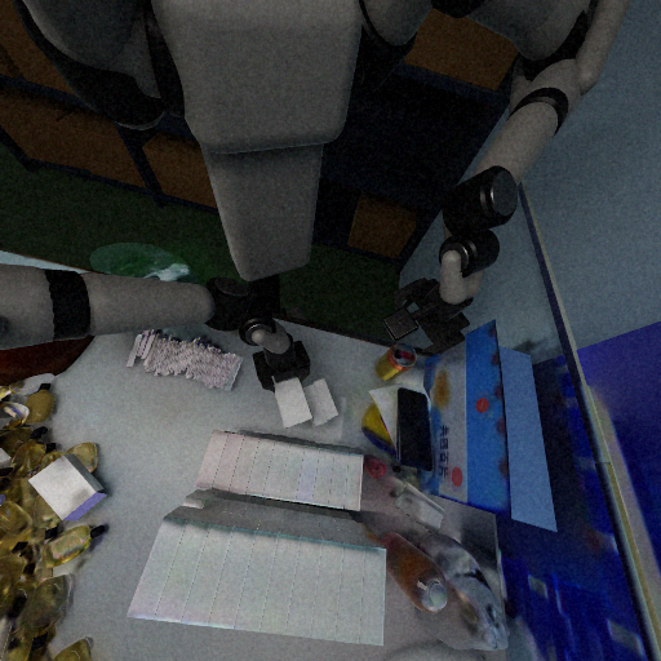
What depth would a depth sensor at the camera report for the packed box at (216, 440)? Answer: 43.6 centimetres
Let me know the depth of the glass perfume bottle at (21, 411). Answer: 45.8 centimetres
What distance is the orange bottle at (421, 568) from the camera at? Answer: 36.7 centimetres
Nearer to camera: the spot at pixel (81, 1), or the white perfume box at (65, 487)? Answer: the spot at pixel (81, 1)
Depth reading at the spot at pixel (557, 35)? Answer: 29.9 centimetres
